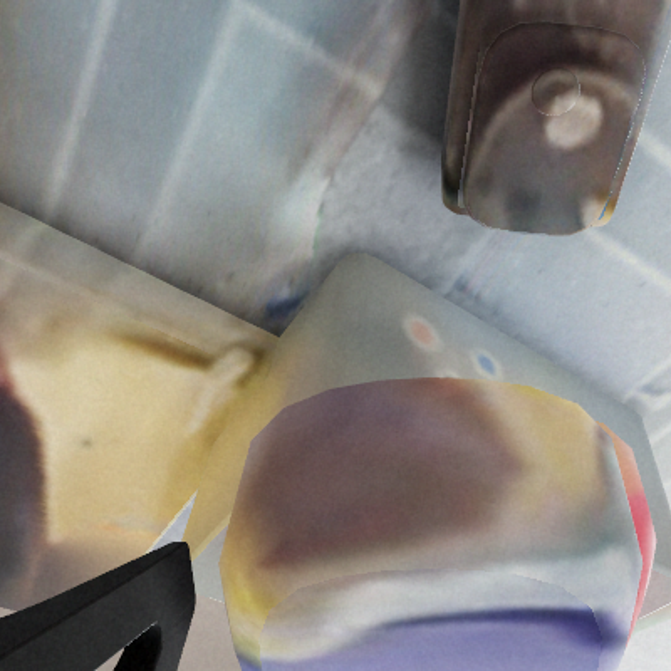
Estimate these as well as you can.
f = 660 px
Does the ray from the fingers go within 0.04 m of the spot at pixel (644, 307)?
No.
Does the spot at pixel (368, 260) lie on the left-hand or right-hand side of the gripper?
left
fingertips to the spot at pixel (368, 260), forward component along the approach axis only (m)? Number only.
0.104
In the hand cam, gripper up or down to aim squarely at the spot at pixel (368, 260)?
up
